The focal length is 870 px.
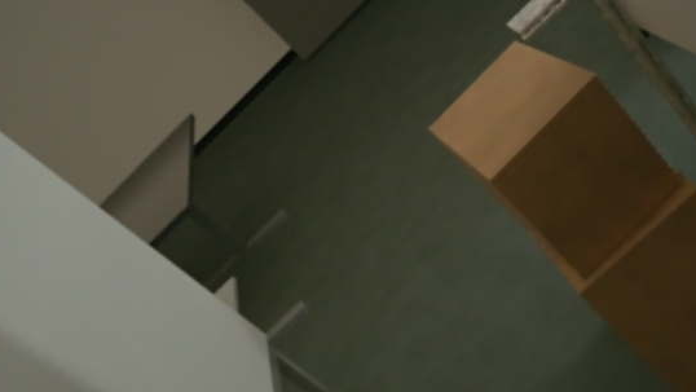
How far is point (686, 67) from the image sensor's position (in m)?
2.826

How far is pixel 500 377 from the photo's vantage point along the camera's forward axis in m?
2.466

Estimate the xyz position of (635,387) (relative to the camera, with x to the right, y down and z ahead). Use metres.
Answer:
(0.704, 0.468, 2.061)

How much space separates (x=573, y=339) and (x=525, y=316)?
0.244m

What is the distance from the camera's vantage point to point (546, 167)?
64.71 inches

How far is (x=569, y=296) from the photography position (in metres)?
2.477

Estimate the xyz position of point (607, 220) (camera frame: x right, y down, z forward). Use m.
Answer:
(0.520, 0.049, 1.709)

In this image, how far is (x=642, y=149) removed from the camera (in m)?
1.675

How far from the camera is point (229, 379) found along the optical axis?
5.418 feet

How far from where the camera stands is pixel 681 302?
1.778 metres

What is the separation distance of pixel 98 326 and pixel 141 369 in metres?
0.097

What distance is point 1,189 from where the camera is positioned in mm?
1546

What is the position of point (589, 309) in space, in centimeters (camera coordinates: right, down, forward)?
(67.5, 31.8, 237.7)

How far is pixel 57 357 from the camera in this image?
128.1cm

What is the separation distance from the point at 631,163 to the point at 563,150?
0.507 ft
